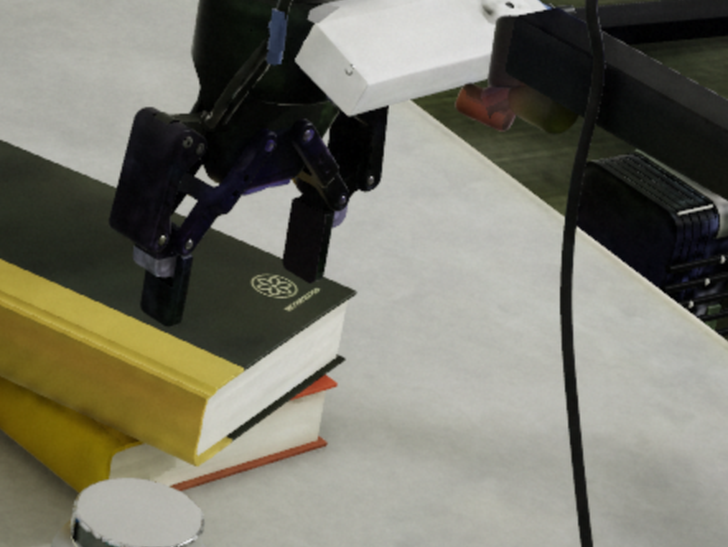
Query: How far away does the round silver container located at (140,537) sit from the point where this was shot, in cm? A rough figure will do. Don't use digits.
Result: one hundred thirty-seven centimetres
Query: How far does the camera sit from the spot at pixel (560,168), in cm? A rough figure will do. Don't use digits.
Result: three hundred ten centimetres
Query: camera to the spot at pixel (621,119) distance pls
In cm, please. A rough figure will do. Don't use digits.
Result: one hundred three centimetres
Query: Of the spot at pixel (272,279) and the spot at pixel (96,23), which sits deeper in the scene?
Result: the spot at pixel (96,23)
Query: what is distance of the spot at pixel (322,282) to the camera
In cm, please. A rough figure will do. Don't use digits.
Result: one hundred fifty-nine centimetres
